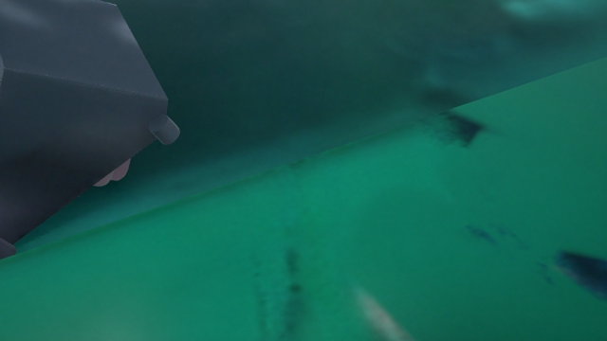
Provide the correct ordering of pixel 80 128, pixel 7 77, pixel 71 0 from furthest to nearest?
pixel 71 0, pixel 80 128, pixel 7 77

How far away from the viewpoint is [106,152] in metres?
0.228

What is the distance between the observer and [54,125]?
21.3 centimetres

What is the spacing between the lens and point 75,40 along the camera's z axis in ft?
0.768

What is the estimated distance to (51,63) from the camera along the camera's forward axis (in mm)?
211

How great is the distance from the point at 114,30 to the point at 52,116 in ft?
0.206

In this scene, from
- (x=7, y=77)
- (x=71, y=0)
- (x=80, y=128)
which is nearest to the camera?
(x=7, y=77)

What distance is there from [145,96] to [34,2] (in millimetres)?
70

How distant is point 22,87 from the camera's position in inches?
7.86

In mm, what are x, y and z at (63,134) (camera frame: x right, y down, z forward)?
(-83, -13, 216)

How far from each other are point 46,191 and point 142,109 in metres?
0.047

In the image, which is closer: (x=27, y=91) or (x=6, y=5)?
(x=27, y=91)

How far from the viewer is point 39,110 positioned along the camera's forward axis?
0.207 metres

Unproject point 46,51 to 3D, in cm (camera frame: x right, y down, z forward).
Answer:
(-8.9, -4.1, 21.6)

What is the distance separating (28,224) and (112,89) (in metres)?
0.063

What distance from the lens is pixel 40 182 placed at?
224 mm

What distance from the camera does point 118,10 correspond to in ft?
0.916

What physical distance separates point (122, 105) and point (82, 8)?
7.1 cm

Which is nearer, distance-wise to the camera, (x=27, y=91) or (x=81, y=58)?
(x=27, y=91)

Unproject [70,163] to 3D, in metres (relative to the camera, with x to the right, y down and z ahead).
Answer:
(-0.084, -0.003, 0.224)

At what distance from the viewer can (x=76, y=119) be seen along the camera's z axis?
0.215 meters

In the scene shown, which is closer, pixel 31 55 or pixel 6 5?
pixel 31 55
